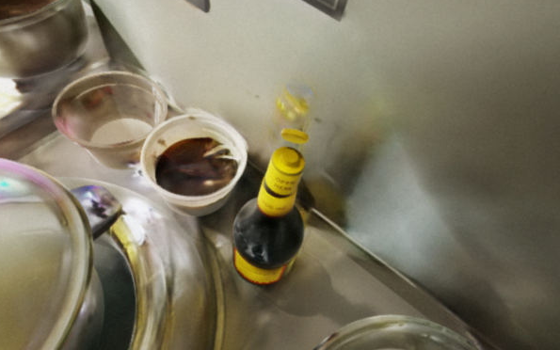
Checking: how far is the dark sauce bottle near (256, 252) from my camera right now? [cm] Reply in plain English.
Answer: As far as I can tell, the dark sauce bottle near (256, 252) is 39.6 cm from the camera.
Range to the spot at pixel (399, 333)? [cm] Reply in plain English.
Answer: The camera depth at the spot at pixel (399, 333) is 42.7 cm.
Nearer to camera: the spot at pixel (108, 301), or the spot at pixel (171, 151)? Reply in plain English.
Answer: Comparing the spot at pixel (108, 301) and the spot at pixel (171, 151), the smaller distance from the camera belongs to the spot at pixel (108, 301).
